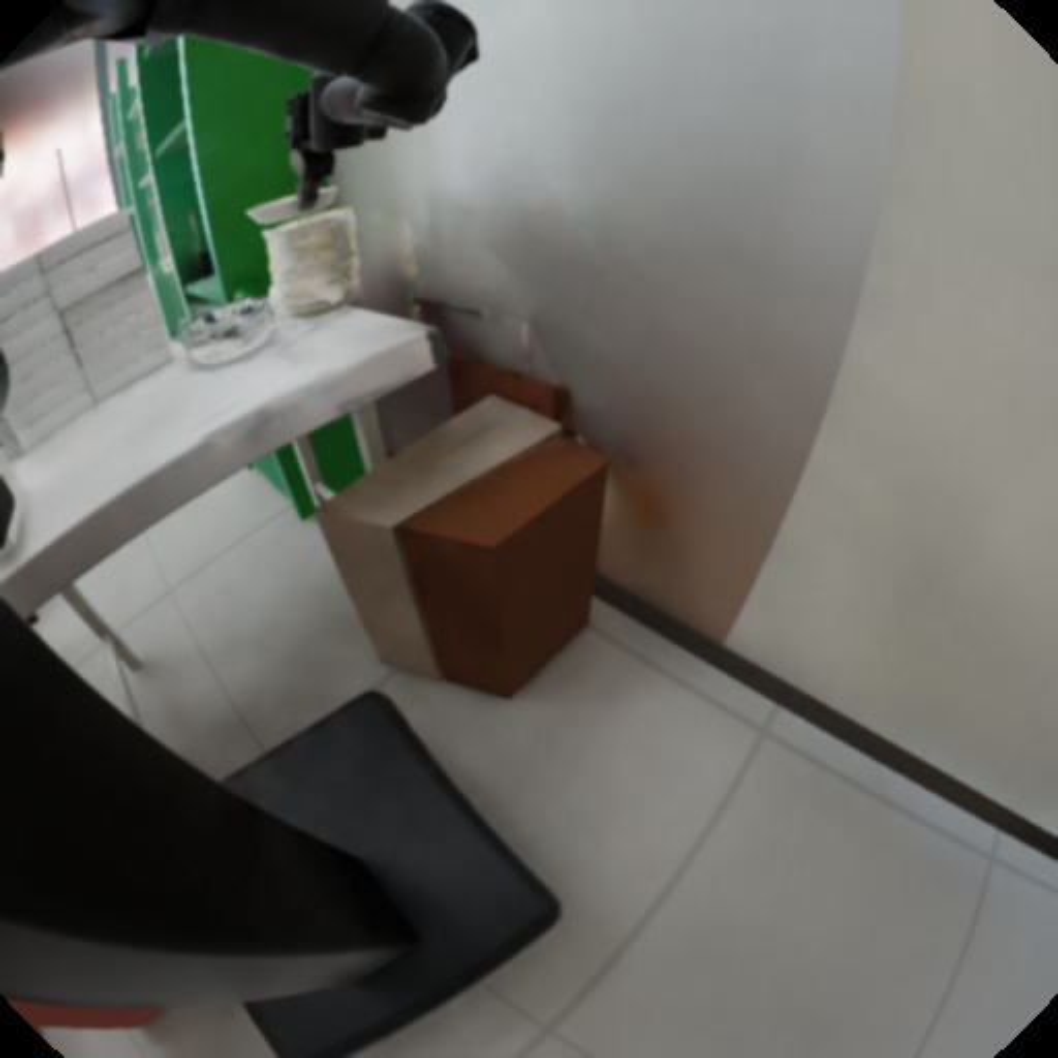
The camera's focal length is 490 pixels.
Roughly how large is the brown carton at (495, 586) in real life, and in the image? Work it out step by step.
Actual size ≈ 40.1 cm
Edges: (428, 626), (601, 525)
Apparent size = √((601 − 428)² + (626 − 525)²) = 200 px
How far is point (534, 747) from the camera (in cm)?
99.0
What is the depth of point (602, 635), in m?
1.201
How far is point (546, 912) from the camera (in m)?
0.579
